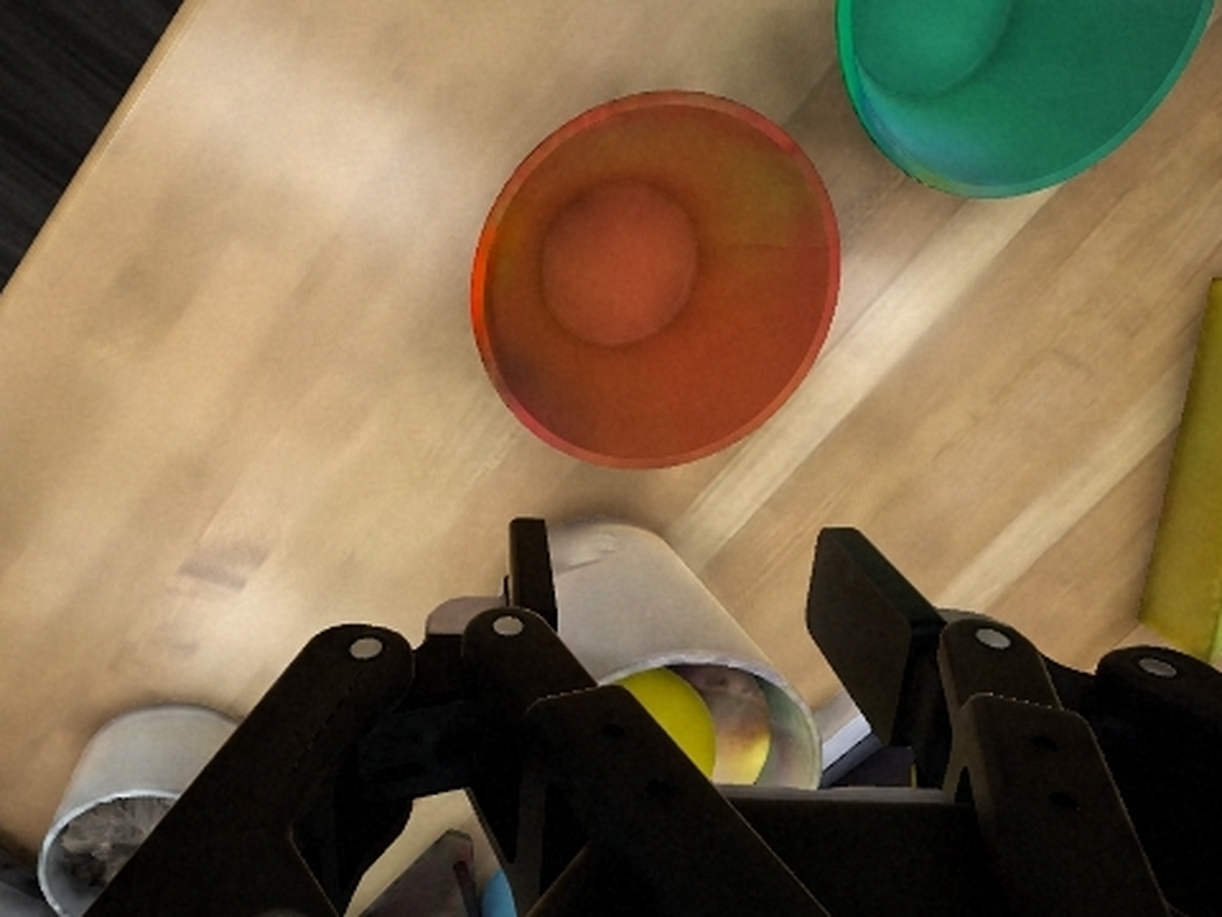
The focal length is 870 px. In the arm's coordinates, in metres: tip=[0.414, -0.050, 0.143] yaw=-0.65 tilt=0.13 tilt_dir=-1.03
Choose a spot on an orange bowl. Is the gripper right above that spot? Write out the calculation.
Orange bowl: pixel (579, 278)
Going straight down, the gripper lands at: (538, 343)
Error right in the image ≈ 0.018 m
Error up in the image ≈ 0.019 m
Image right, in the arm's axes = (cos(yaw), sin(yaw)) = (cos(-0.65), sin(-0.65)) = (0.796, -0.605)
Image up, in the arm's axes = (-sin(yaw), cos(yaw)) = (0.605, 0.796)
Move = error right × image right + error up × image up = 0.018 × (0.796, -0.605) + 0.019 × (0.605, 0.796) = (0.026, 0.004) m
Target = tip + move = (0.414, -0.050) + (0.026, 0.004) = (0.440, -0.046) m
Distance to move = √(0.026² + 0.004²) = 0.026 m
Lined up (within 0.02 m)? 0.026 ≥ 0.02, so no
